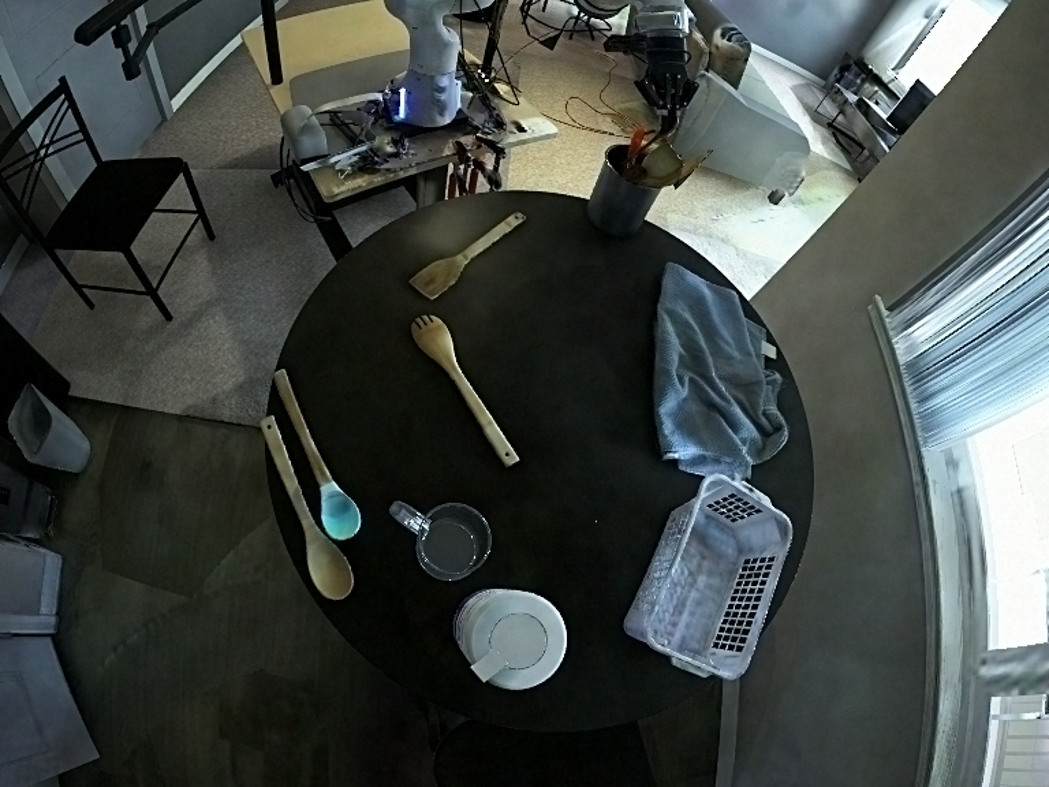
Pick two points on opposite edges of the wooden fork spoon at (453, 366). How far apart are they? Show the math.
Real size ≈ 29.1 cm
Edges: (418, 317), (517, 455)
Size in pixels = √((517 - 418)² + (455 - 317)²) = 170 px
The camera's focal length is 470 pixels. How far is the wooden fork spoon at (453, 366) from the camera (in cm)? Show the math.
Depth = focal length × real size / size in pixels = 470 × 29.1 / 170 = 80.5 cm
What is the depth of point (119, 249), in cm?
105.9
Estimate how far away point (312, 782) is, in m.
0.963
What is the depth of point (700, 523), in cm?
74.8
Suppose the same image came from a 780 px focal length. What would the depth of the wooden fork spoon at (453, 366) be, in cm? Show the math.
Depth = focal length × real size / size in pixels = 780 × 29.1 / 170 = 133.5 cm
